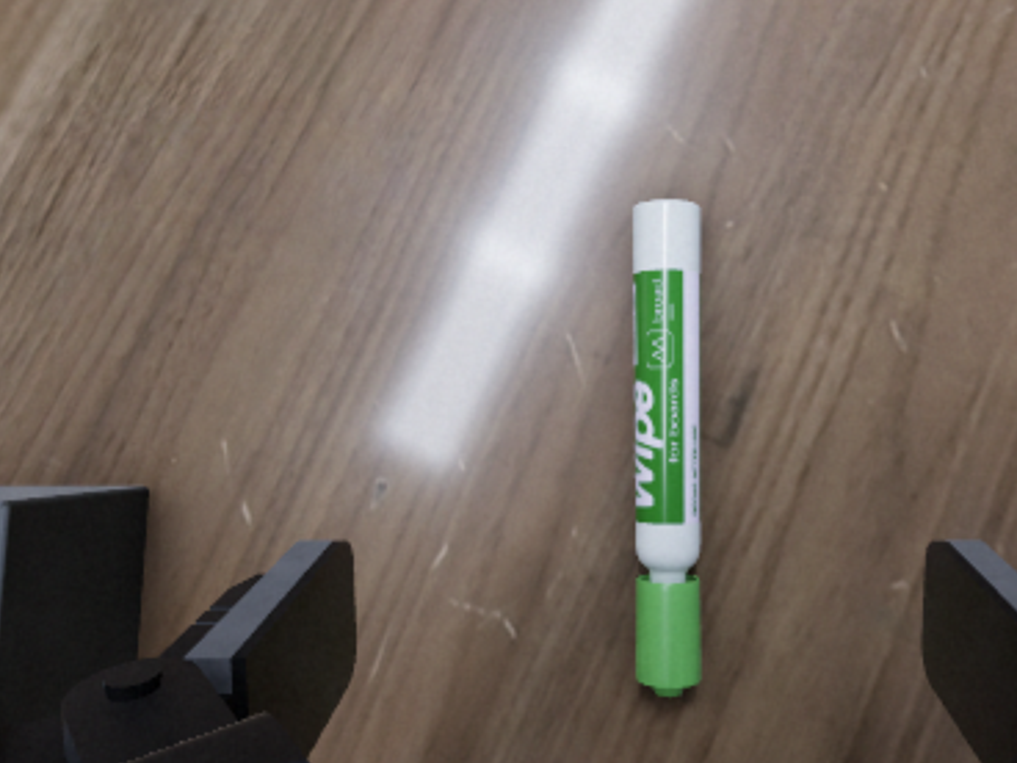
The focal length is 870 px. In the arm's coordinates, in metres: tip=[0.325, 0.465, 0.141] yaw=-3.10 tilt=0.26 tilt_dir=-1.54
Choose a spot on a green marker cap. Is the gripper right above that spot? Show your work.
Green marker cap: pixel (670, 609)
Spot straight below the gripper: (629, 523)
Offset right in the picture: about 0.009 m
Offset up in the picture: about -0.018 m
Picture right, in the arm's axes = (cos(yaw), sin(yaw)) = (cos(-3.10), sin(-3.10)) = (-0.999, -0.042)
Picture up, in the arm's axes = (-sin(yaw), cos(yaw)) = (0.042, -0.999)
Move = offset right * picture right + offset up * picture up = 0.009 * (-0.999, -0.042) + (-0.018) * (0.042, -0.999) = (-0.010, 0.018) m
Target = tip + move = (0.325, 0.465) + (-0.010, 0.018) = (0.315, 0.483) m
Length of the move = sqrt((-0.010)^2 + 0.018^2) = 0.021 m
Lined up (within 0.02 m)? 0.021 >= 0.02, so no
